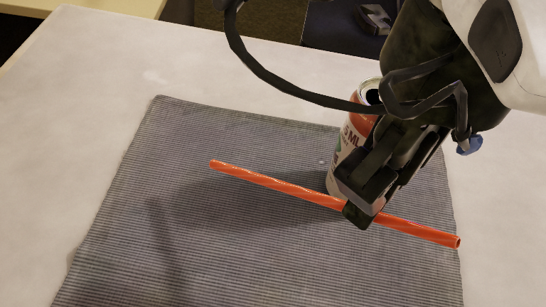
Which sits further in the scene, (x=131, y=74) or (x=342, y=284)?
(x=131, y=74)

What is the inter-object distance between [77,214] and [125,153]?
8.2 cm

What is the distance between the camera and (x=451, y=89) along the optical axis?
0.637ft

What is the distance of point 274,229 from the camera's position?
485mm

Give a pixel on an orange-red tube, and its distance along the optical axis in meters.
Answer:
[281,184], 0.423 meters

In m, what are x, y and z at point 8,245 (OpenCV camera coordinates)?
(-0.221, 0.077, 0.444)

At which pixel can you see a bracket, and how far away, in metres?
[371,21], 0.800 metres

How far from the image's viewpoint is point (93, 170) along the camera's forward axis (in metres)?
0.515

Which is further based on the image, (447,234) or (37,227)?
(37,227)

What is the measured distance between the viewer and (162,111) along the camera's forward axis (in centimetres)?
58.5

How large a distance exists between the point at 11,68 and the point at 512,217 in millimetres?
570

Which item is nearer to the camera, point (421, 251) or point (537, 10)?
point (537, 10)

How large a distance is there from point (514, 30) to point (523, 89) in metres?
0.022

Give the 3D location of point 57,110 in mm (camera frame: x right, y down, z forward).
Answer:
(-230, -46, 570)

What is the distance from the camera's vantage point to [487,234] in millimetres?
515

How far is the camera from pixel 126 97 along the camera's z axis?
59.9 cm

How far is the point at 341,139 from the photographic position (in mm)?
473

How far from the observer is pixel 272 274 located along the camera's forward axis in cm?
45.1

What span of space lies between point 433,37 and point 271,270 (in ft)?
0.888
